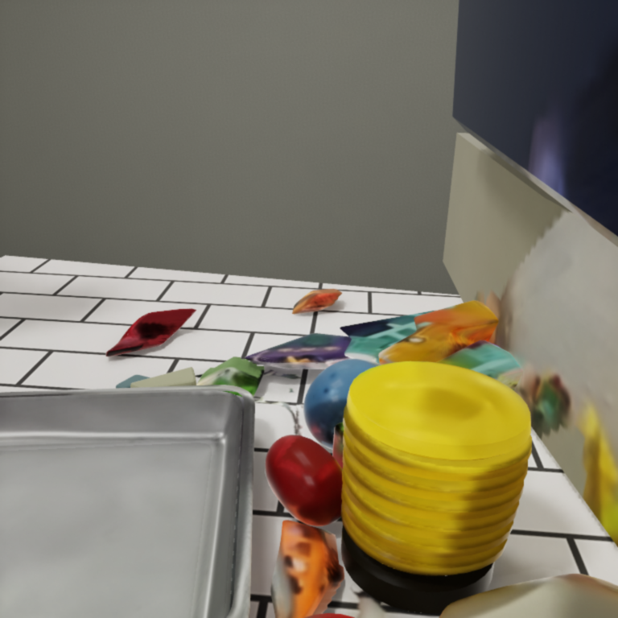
Q: What depth does the camera see the orange toy at pixel (306,548) at?
1. 13.9 inches
2. 2.6 inches
3. 4.5 inches
4. 7.9 inches
A: 1
Q: Checking: how far is pixel (366,414) from my camera right now?
1. 21.7 inches
2. 13.0 inches
3. 7.7 inches
A: 2
Q: How far off is pixel (363,578) from whoever took this picture?
1. 9.6 inches
2. 19.8 inches
3. 13.8 inches
A: 3
Q: How long would a straight line from the orange toy at pixel (306,548) to the red curved sheet at pixel (154,323) be?
1. 13.0 inches
2. 53.6 inches
3. 33.4 inches
4. 20.9 inches
A: 1
Q: At what distance from the camera does the small orange wedge at pixel (320,300) appear?
1. 58.1 inches
2. 13.4 inches
3. 6.4 inches
4. 27.9 inches
A: 4
Q: Which has the larger depth value, the red curved sheet at pixel (154,323) or pixel (412,556)?
1. pixel (412,556)
2. the red curved sheet at pixel (154,323)
A: 2
Q: is the camera less than 5 inches away from pixel (384,418)
1. No
2. Yes
A: 1
